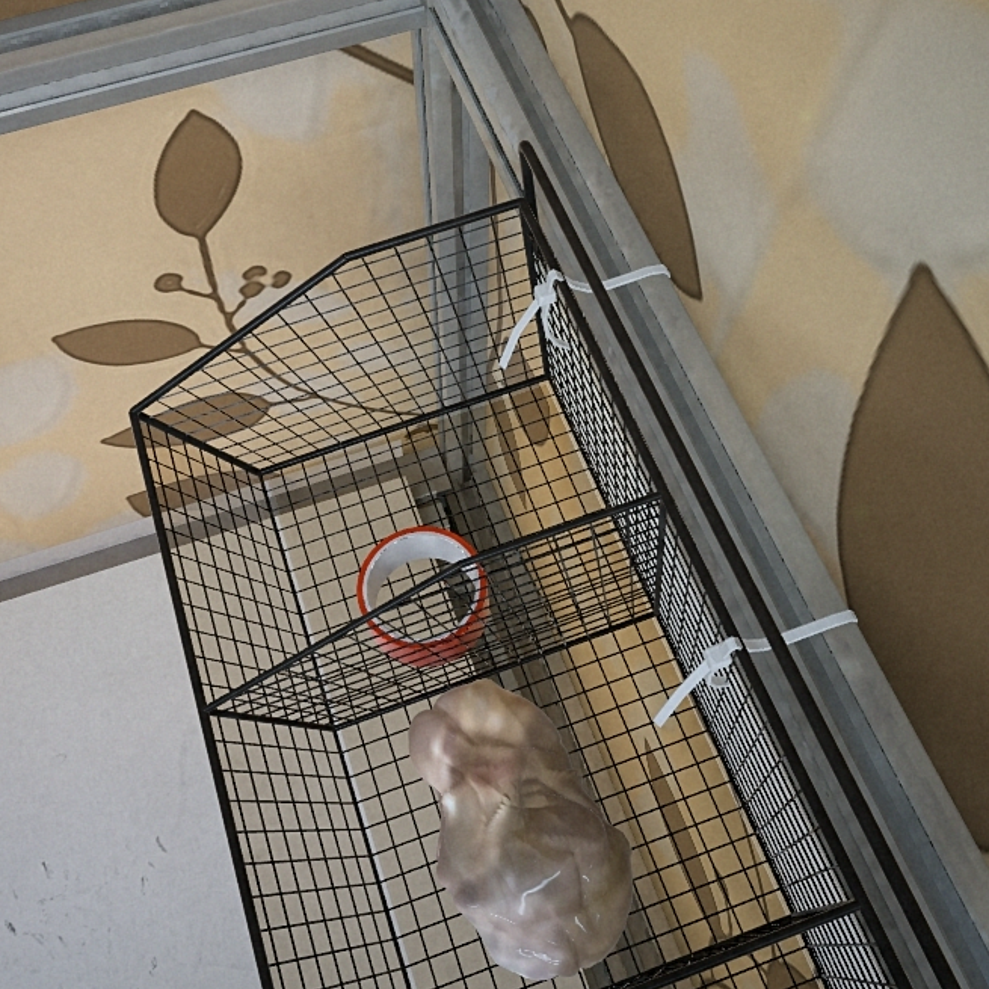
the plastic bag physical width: 5.6 cm.
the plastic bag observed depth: 33.4 cm.
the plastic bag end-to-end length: 9.7 cm.
